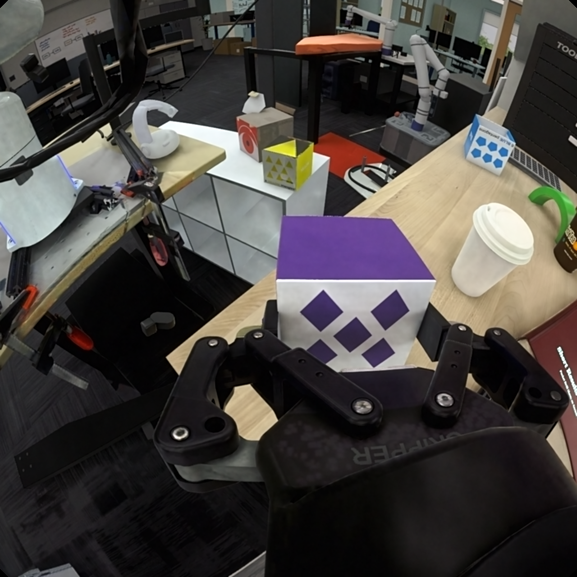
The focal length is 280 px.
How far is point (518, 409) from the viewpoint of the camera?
0.067 m

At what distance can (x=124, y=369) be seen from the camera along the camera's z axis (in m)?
1.097

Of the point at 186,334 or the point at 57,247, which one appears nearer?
the point at 57,247

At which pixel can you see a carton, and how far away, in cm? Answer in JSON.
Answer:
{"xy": [256, 119], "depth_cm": 81.1}

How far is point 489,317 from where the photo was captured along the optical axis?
277 millimetres

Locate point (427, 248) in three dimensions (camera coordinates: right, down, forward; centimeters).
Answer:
(18.4, -5.3, 33.3)

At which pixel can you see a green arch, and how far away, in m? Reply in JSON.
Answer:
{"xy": [567, 212], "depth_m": 0.317}

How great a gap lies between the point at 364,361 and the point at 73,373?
0.520 metres

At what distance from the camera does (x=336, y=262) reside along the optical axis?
0.140m

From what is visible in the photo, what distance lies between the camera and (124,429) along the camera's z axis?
82.3 centimetres

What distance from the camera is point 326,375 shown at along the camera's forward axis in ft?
0.269

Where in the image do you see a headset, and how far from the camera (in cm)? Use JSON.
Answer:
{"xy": [157, 149], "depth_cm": 45.3}

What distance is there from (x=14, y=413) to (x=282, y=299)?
6.059ft

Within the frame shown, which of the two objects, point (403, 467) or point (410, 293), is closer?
point (403, 467)

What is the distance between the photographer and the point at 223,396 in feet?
0.362

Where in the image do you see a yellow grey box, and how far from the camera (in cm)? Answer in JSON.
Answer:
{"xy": [292, 162], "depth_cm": 71.9}

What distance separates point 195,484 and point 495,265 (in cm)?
30.7

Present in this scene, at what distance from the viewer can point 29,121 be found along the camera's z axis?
224mm

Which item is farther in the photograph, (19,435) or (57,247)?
(19,435)

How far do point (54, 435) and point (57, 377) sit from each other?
0.383 meters

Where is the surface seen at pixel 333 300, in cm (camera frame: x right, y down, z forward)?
(2.2, 0.6, 13.4)
